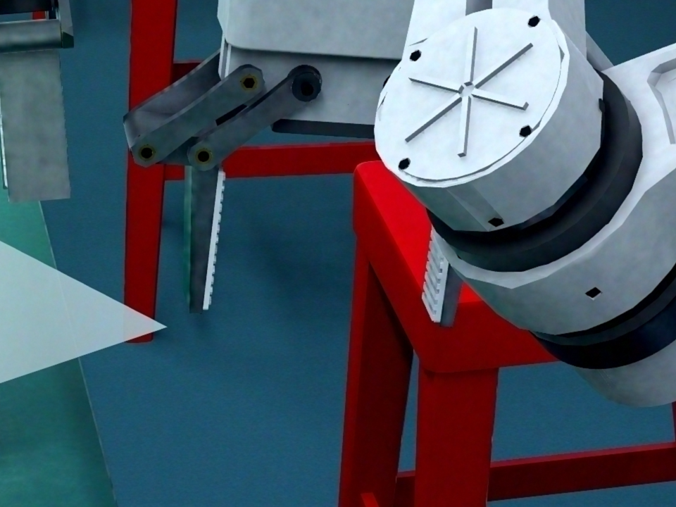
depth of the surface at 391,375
~2.33 m.
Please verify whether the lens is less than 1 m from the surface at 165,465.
No.
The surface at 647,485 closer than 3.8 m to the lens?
Yes.
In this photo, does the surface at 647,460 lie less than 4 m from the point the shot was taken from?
Yes.
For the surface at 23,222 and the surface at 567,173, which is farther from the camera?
The surface at 23,222.
